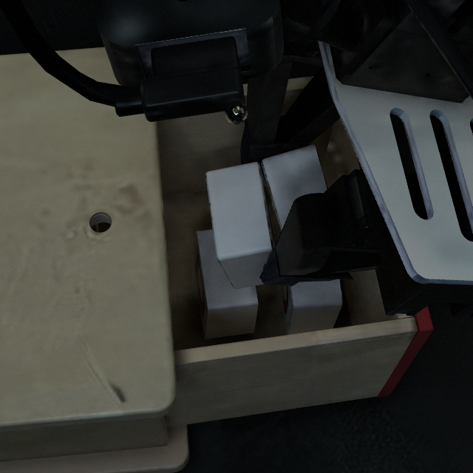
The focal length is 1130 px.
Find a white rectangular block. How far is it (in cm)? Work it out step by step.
Position in the image: (247, 256)
Edge pixels: (233, 166), (253, 285)
Size in pixels = sqrt((253 - 233)**2 + (285 - 166)**2) = 121 px
Real size ~ 4.9 cm
Depth = focal length * real size / size in pixels = 1130 * 4.9 / 121 = 45.8 cm
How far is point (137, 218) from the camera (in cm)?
42.0
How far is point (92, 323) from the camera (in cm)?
40.3
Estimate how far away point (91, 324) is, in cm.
40.3
